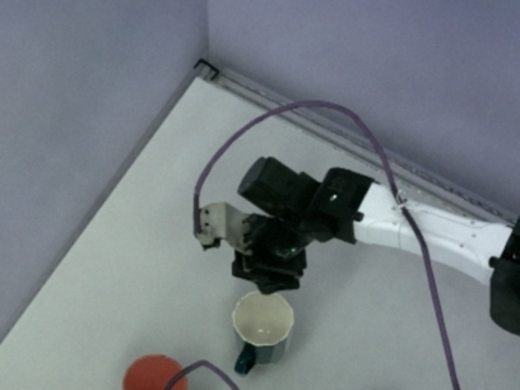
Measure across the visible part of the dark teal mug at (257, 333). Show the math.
Real size ~ 7.9 cm
Edges: (234, 334), (291, 332)
Size in the image = sqrt((291 - 234)**2 + (334 - 332)**2) = 57 px
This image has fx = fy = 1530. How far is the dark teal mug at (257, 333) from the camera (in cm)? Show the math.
Distance from the camera = focal length * real size / size in the image = 1530 * 7.9 / 57 = 212.1 cm
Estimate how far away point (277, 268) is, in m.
2.00
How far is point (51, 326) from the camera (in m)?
2.26
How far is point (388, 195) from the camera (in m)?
1.84
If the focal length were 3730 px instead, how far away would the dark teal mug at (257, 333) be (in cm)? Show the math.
Distance from the camera = focal length * real size / size in the image = 3730 * 7.9 / 57 = 517.0 cm
